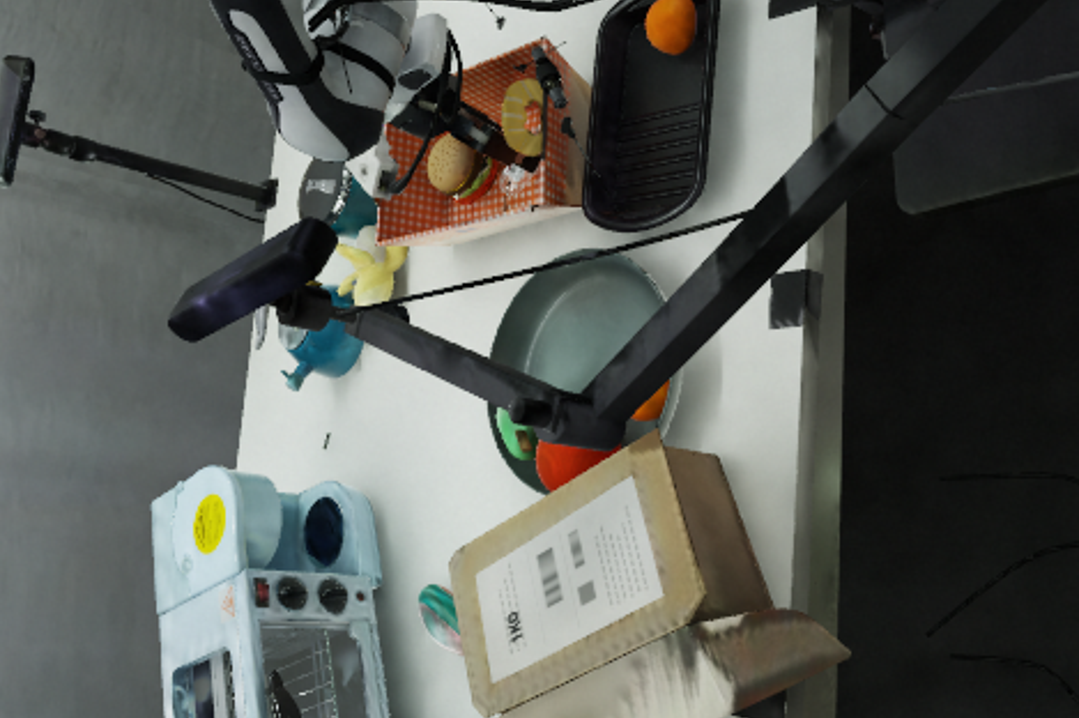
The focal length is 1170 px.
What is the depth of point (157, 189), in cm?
216.9
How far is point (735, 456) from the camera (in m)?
1.030
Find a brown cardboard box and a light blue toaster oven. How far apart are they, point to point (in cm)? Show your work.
Brown cardboard box: pixel (606, 578), depth ≈ 96.5 cm
Light blue toaster oven: pixel (242, 652), depth ≈ 121.7 cm
Gap across the image ≈ 36.0 cm
Depth gap = 121.7 - 96.5 = 25.2 cm
Total distance = √(gap across the image² + depth gap²) = √(36.0² + 25.2²) = 43.9 cm
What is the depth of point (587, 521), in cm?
99.7
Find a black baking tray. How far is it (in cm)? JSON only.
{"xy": [666, 171], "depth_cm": 114.5}
